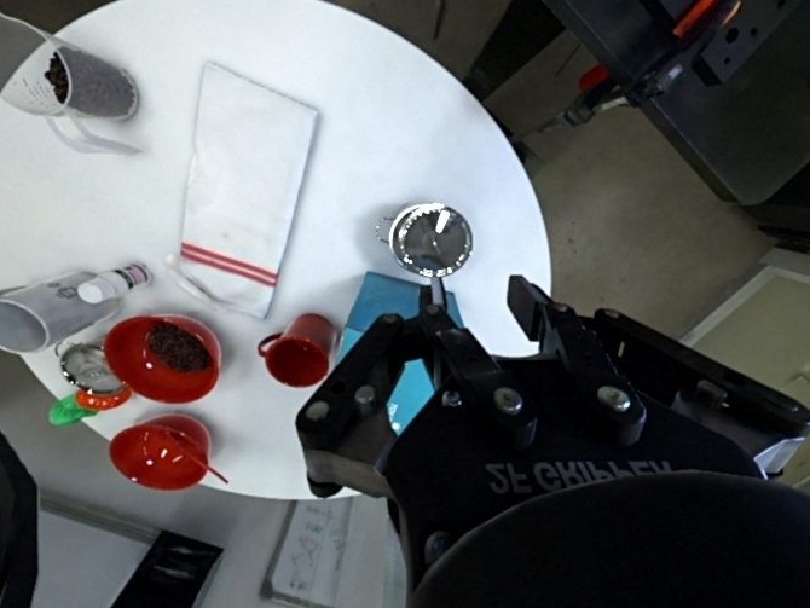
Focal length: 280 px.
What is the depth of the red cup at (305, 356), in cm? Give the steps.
Actual size ≈ 9.3 cm
Edges: (287, 328), (321, 379)
Apparent size = √((321 - 287)² + (379 - 328)²) = 61 px
Depth = focal length × actual size / apparent size = 280 × 9.3 / 61 = 42.7 cm
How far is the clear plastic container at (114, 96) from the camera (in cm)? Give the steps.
Actual size ≈ 8.0 cm
Edges: (42, 115), (75, 46)
Apparent size = √((75 - 42)² + (115 - 46)²) = 76 px
Depth = focal length × actual size / apparent size = 280 × 8.0 / 76 = 29.5 cm
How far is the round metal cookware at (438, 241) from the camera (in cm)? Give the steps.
Actual size ≈ 9.8 cm
Edges: (398, 241), (472, 241)
Apparent size = 472 - 398 = 74 px
Depth = focal length × actual size / apparent size = 280 × 9.8 / 74 = 37.1 cm
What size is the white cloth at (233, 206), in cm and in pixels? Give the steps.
Actual size ≈ 33.3 cm
Edges: (210, 304), (263, 85)
Apparent size = √((263 - 210)² + (304 - 85)²) = 225 px
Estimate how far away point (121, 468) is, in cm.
49.3
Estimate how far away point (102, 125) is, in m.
0.36
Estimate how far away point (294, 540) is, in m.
1.11
